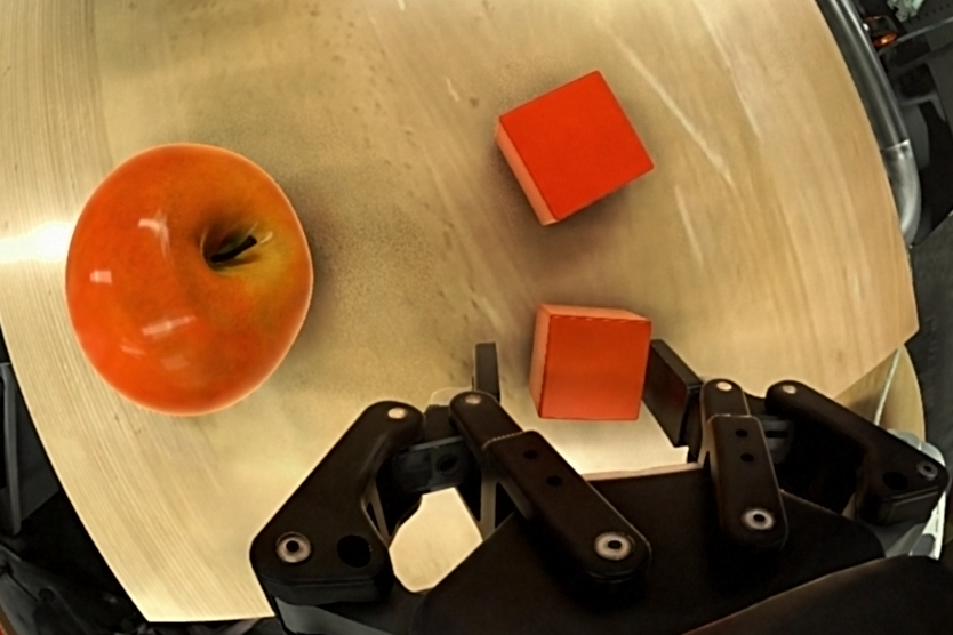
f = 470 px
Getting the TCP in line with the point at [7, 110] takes 29.1 cm to the left and 11.5 cm up.
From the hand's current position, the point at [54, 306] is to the left.
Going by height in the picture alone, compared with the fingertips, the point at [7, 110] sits higher.
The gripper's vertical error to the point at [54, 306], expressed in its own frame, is 1.3 cm up.
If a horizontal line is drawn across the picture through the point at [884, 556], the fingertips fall above it.
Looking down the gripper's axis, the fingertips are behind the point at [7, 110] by 2.4 cm.
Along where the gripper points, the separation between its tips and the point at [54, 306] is 0.5 cm.
